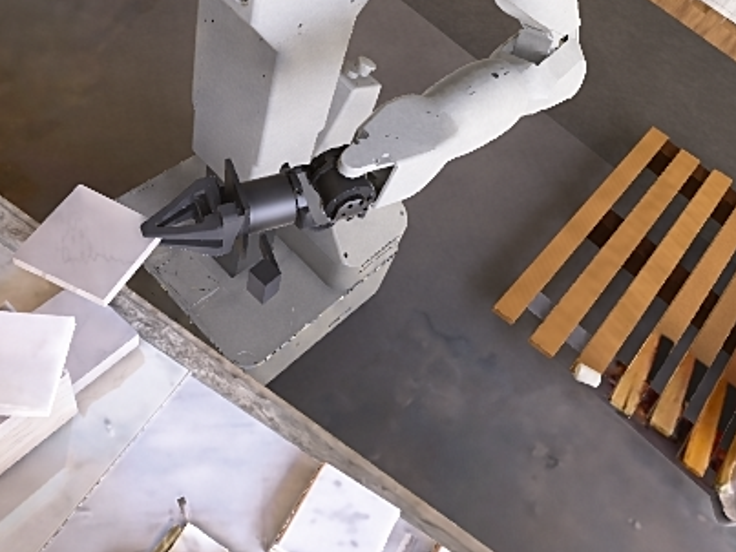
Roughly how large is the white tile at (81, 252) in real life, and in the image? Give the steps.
Actual span ≈ 10.0 cm
Edges: (56, 283), (122, 204)
Apparent span = √((122 − 56)² + (283 − 204)²) = 103 px
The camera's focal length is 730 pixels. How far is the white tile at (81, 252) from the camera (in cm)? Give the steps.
Distance = focal length × actual span / apparent span = 730 × 10.0 / 103 = 70.9 cm
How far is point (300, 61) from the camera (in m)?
1.064
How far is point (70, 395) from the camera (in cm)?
75.0
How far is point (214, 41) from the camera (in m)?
1.112
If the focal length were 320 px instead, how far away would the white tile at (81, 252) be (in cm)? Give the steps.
Distance = focal length × actual span / apparent span = 320 × 10.0 / 103 = 31.1 cm
